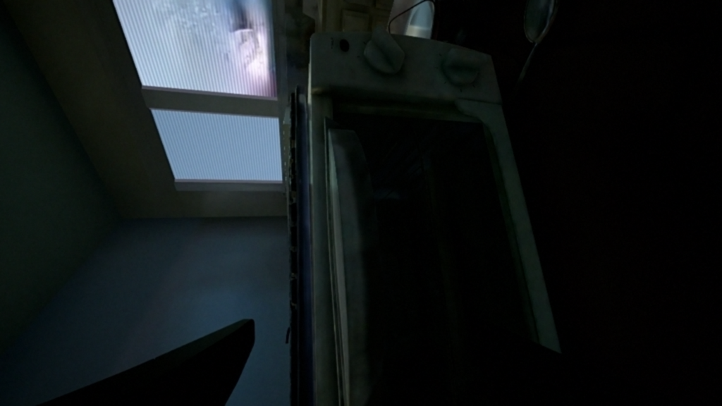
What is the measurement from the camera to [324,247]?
17.1cm

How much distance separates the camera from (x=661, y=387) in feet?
0.492

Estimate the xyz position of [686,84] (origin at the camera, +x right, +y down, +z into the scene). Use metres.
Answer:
(0.184, -0.067, 0.139)

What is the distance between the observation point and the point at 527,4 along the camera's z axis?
226 millimetres

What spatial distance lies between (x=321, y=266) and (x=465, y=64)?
0.213 m

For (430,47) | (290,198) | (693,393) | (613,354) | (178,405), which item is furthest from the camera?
(290,198)

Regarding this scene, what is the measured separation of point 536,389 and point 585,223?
0.179 meters

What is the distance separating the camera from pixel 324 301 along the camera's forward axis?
0.161 meters

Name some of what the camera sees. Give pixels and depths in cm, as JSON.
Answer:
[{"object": "spoon", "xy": [543, 13], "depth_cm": 21.9}, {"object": "black keyboard", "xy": [300, 260], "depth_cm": 20.8}]

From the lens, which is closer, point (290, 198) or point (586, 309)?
point (586, 309)

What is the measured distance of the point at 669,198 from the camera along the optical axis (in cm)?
14.6

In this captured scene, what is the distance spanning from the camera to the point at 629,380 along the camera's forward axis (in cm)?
16.4

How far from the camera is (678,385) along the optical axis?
14.3 cm

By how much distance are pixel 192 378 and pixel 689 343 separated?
24.4cm

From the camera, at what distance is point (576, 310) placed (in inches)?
7.71

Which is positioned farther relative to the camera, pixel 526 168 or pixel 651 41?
pixel 526 168

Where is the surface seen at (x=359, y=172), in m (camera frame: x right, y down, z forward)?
(-0.001, -0.018, 0.143)
